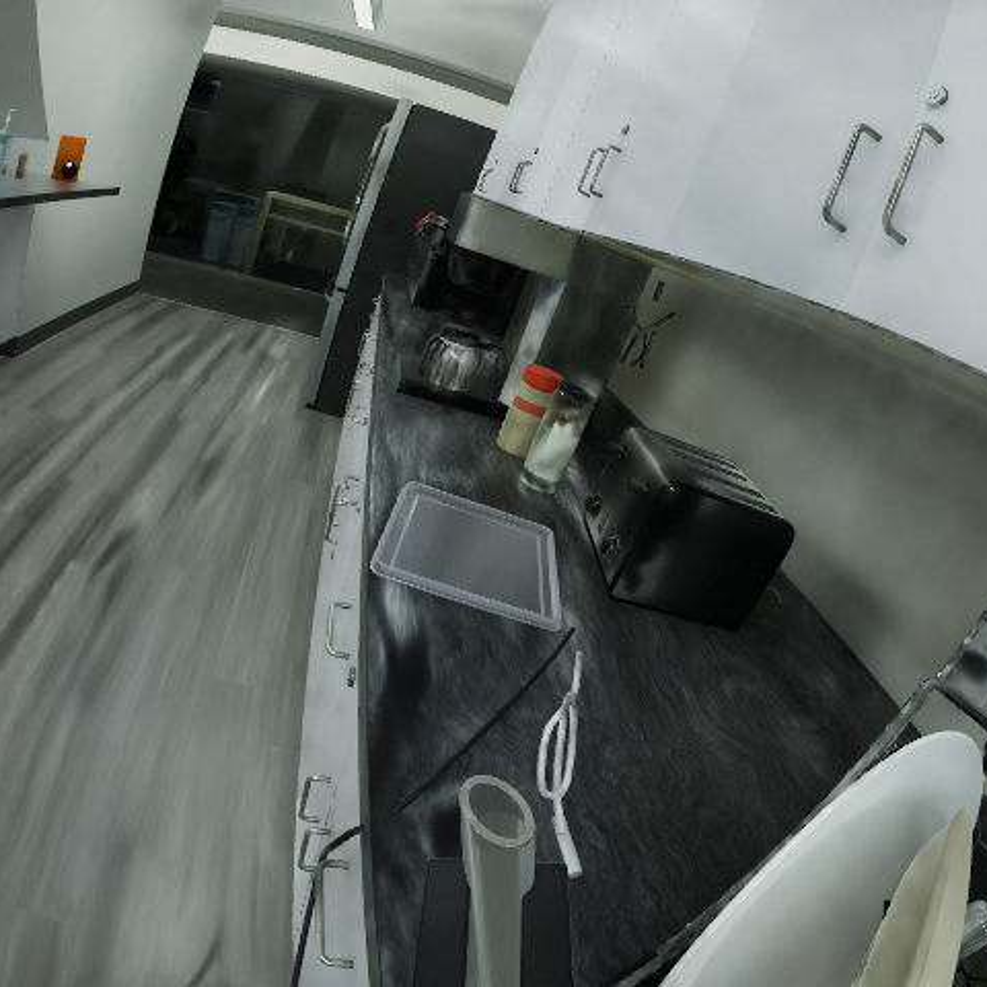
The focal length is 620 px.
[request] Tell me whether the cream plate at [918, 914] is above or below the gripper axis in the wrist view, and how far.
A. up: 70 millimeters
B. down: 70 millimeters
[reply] B.
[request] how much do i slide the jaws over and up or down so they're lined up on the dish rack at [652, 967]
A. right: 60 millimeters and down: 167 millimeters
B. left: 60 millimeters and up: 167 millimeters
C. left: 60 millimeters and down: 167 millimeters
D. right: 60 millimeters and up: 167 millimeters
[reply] A.
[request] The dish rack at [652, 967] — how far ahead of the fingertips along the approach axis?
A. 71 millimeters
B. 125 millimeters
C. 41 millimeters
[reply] A.
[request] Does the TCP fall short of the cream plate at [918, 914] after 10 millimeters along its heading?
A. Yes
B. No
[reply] A.
